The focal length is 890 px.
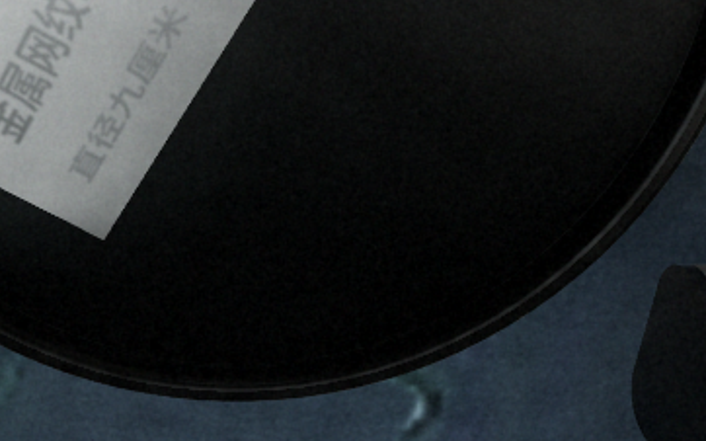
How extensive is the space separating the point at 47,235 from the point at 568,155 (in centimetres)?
4.8

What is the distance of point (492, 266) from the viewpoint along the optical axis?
3.41 inches

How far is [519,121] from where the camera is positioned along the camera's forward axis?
80mm

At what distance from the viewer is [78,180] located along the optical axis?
78mm

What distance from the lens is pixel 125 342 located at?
0.09 metres

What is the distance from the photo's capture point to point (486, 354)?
20.8cm

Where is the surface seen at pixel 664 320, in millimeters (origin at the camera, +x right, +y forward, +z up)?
(34, 103, -11)

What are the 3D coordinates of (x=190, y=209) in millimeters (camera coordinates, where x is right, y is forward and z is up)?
(-15, 80, 1)

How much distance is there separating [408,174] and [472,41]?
13 mm

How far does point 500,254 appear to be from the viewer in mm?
86

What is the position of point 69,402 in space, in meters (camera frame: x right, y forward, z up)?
(-0.067, 0.202, -0.043)

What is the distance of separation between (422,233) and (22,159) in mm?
37

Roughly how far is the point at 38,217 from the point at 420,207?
35 mm

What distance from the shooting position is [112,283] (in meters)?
0.08

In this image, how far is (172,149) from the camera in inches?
3.05

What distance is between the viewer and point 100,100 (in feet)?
0.24
